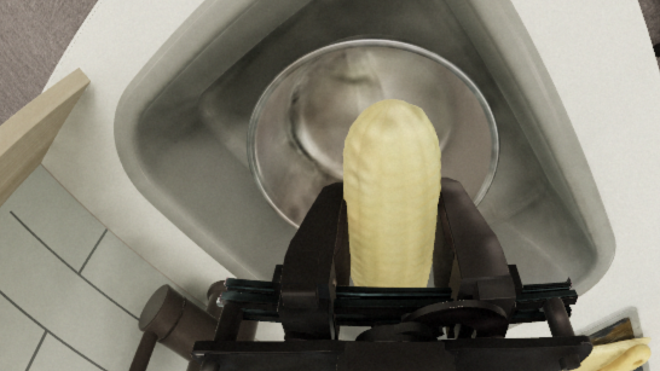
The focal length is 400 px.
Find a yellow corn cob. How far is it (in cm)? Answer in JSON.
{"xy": [381, 192], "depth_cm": 11.2}
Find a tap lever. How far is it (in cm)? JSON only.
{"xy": [162, 305], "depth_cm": 15.9}
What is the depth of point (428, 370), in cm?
7.8
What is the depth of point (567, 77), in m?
0.142
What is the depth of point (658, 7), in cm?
70.6
